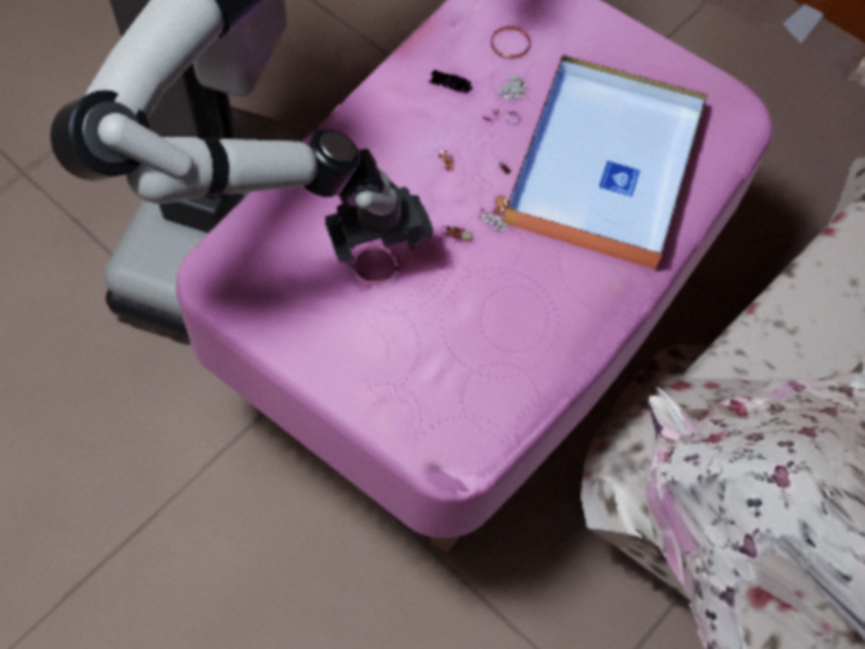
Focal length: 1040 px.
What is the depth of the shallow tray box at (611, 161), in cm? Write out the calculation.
Real size ≈ 24.0 cm
Opposite edges: (531, 139), (683, 182)
Apparent size = √((683 - 531)² + (182 - 139)²) = 158 px
Distance from the camera = focal length × real size / apparent size = 1040 × 24.0 / 158 = 158.0 cm
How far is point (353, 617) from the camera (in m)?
1.862
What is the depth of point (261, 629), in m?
1.854
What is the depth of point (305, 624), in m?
1.857
